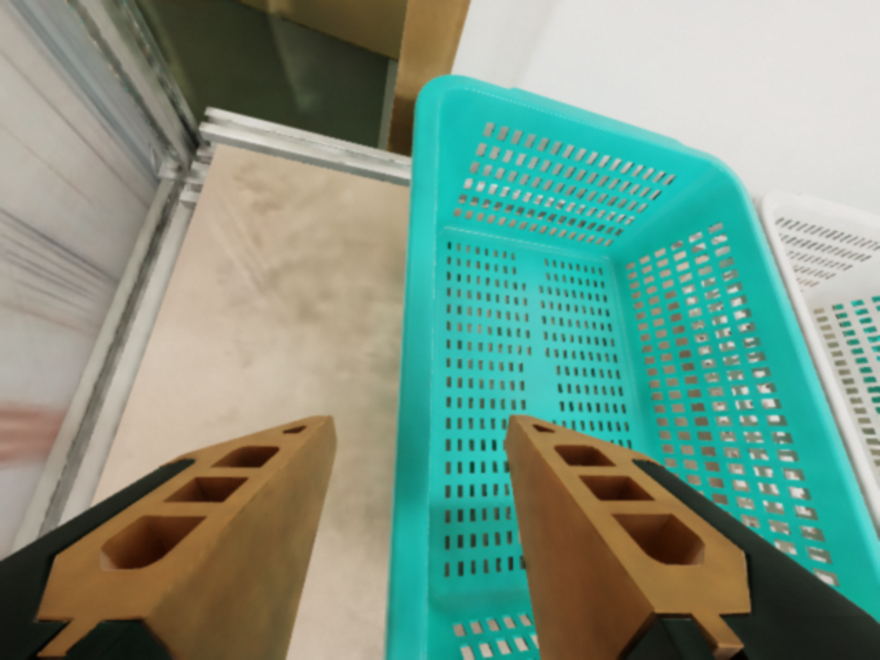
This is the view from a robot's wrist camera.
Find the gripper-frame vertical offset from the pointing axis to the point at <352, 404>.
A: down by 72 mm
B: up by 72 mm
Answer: A
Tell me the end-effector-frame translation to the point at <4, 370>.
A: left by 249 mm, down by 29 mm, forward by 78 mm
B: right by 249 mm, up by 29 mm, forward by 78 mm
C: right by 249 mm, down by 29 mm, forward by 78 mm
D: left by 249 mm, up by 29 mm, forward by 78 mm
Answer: A
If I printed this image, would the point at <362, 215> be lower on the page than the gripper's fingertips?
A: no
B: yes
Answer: A
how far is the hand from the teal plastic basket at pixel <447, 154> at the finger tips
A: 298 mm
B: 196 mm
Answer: B
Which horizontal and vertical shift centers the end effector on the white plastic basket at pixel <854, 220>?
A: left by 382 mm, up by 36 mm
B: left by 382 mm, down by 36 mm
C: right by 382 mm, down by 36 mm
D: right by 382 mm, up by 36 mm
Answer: D
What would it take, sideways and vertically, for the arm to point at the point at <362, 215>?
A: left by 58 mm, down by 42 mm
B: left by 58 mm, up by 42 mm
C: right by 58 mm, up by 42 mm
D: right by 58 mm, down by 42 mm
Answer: B
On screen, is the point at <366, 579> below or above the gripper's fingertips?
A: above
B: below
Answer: B
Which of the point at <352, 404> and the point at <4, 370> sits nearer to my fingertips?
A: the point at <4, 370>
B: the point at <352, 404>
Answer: B
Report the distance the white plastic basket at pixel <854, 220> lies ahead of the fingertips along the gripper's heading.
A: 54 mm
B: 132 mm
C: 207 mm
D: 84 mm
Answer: C
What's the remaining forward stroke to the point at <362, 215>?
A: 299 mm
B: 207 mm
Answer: B
